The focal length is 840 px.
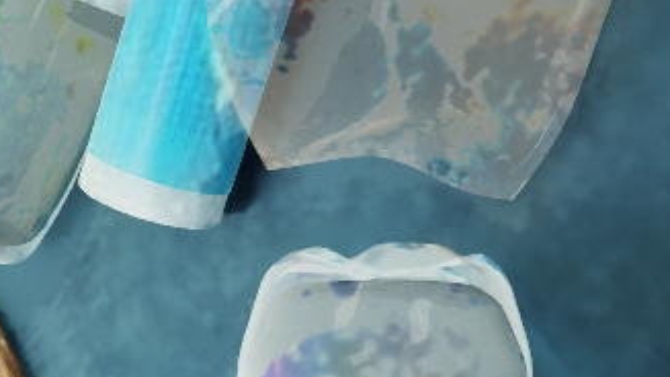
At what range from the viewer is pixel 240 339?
277 mm

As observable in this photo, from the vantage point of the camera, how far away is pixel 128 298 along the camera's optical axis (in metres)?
0.308

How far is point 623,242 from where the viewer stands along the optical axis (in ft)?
0.684

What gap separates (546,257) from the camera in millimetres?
220

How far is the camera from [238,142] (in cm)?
26.1

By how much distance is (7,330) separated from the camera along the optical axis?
0.345 m

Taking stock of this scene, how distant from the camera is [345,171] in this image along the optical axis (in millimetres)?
258

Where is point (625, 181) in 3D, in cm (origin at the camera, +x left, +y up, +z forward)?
(-7.4, 0.2, 20.9)

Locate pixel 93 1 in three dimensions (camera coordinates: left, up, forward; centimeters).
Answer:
(7.8, 6.1, 28.6)

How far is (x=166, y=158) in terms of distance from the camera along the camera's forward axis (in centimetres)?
24.8

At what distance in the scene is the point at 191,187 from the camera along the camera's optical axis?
0.253 m

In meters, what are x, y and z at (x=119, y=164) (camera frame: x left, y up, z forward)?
(0.061, 0.006, 0.250)
